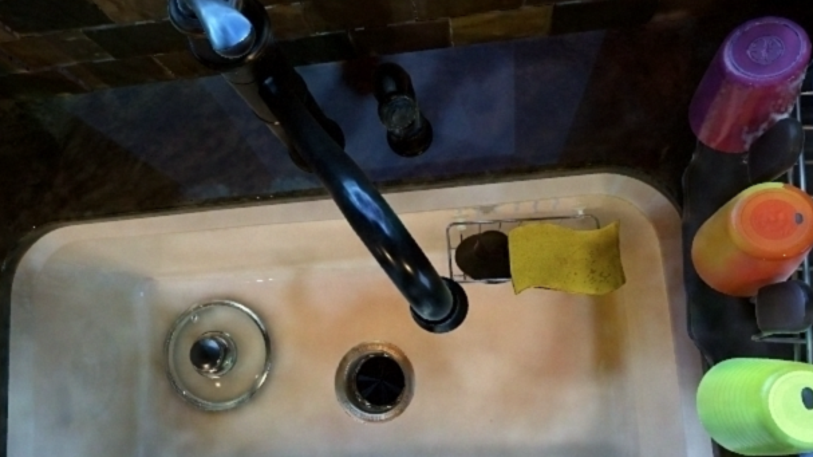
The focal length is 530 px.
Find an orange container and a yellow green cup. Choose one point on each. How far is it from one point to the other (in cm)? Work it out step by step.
Orange container: at (752, 232), depth ≈ 36.2 cm
Yellow green cup: at (766, 418), depth ≈ 34.3 cm
Gap across the image ≈ 12.3 cm
Depth gap = 36.2 - 34.3 = 1.9 cm
Straight-line distance = sqrt(gap across the image^2 + depth gap^2) = sqrt(12.3^2 + 1.9^2) = 12.4 cm
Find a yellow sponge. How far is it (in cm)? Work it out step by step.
Pixel: (561, 251)
Edges: (510, 261), (619, 256)
Size in the image = sqrt((619 - 510)^2 + (261 - 256)^2) = 109 px
True size ≈ 11.5 cm
Depth = focal length * true size / size in the image = 530 * 11.5 / 109 = 55.9 cm
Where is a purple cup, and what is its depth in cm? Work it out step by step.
Pixel: (734, 114)
Edges: (710, 63), (794, 105)
Size in the image = sqrt((794 - 710)^2 + (105 - 63)^2) = 94 px
True size ≈ 7.0 cm
Depth = focal length * true size / size in the image = 530 * 7.0 / 94 = 39.5 cm
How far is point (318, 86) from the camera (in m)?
0.558
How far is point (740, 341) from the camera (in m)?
0.462
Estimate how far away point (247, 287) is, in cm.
76.1
